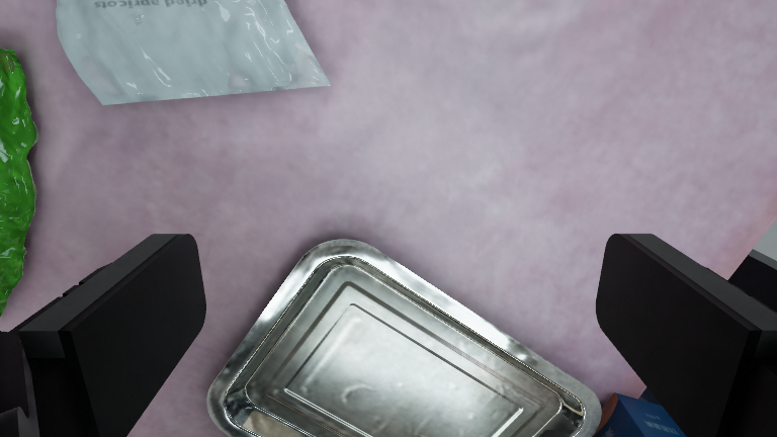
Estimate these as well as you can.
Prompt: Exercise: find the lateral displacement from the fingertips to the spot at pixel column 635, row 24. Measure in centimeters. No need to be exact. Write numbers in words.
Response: right fourteen centimetres

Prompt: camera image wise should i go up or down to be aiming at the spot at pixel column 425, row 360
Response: down

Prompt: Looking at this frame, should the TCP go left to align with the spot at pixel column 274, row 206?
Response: yes

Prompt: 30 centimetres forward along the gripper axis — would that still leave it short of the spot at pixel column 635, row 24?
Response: no

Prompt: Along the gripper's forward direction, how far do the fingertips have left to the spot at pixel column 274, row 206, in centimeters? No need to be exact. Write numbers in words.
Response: nineteen centimetres

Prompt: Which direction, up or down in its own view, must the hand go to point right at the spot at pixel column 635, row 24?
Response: up

